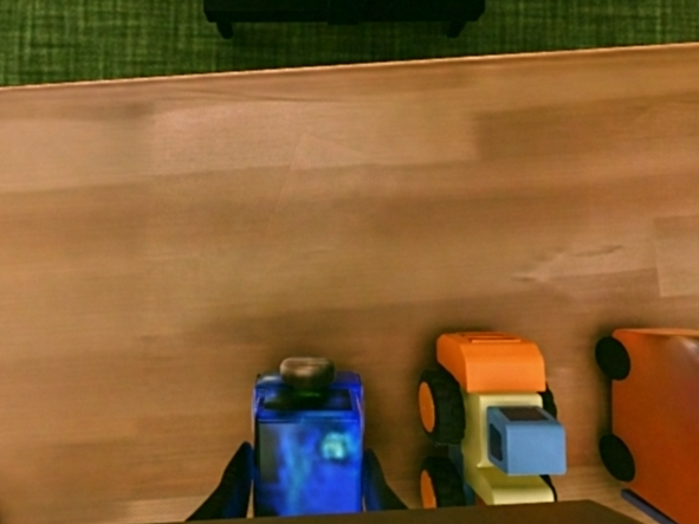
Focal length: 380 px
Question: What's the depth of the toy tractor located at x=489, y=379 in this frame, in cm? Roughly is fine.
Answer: It's about 17 centimeters away.

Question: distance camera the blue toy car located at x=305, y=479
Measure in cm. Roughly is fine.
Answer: Close to 14 centimeters.

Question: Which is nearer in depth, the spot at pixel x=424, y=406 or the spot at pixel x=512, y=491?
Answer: The closer one is the spot at pixel x=512, y=491.

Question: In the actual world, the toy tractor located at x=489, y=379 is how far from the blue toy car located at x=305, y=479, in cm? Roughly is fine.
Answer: Around 9 centimeters, point to point.

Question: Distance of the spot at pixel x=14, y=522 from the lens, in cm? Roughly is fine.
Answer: I'd estimate 18 centimeters.

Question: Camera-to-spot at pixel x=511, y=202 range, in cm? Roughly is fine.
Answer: Roughly 22 centimeters from the viewpoint.

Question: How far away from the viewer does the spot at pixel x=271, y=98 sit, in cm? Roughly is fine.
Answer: Estimated at 20 centimeters.

